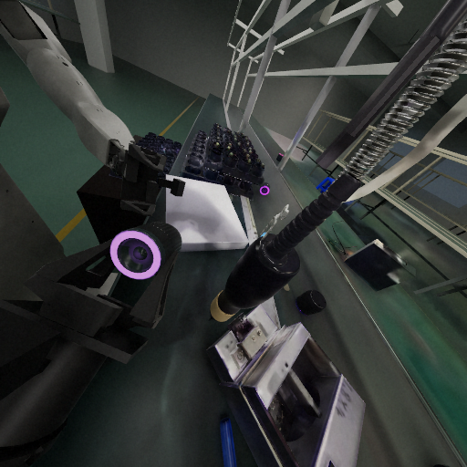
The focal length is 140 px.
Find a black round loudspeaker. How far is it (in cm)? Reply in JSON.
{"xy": [150, 248], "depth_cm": 15.0}
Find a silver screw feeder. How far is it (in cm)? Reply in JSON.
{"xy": [324, 400], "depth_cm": 20.0}
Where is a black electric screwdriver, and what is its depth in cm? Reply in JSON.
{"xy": [263, 278], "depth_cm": 10.4}
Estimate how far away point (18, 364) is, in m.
0.060
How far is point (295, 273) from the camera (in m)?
0.102
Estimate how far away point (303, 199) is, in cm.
105.6
